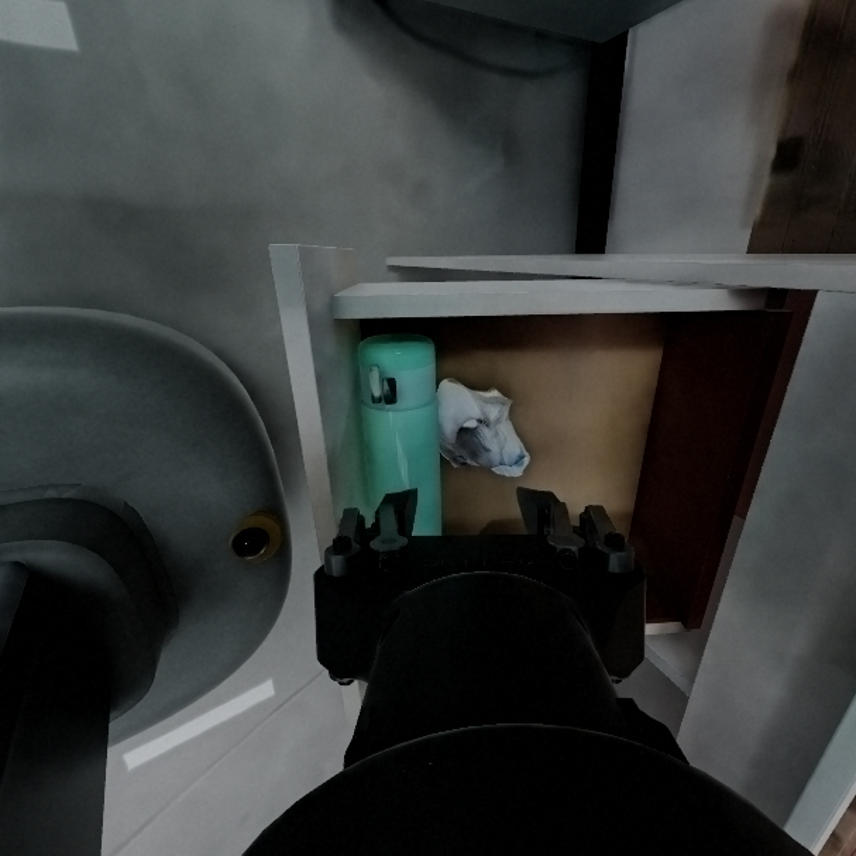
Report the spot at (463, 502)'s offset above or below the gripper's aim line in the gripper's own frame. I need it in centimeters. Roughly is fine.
Down: 7 cm.
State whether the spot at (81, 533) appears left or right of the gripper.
Left.
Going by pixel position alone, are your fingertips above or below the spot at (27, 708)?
Above.
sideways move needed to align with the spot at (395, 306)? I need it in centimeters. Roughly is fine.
Left: 4 cm.
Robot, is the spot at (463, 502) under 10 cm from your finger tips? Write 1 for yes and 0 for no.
0
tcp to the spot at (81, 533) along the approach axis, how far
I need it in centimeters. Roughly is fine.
12 cm.
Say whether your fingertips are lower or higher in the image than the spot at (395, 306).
Lower.
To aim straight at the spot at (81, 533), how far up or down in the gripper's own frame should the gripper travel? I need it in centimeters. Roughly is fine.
Down: 7 cm.
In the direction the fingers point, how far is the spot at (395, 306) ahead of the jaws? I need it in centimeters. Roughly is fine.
2 cm.
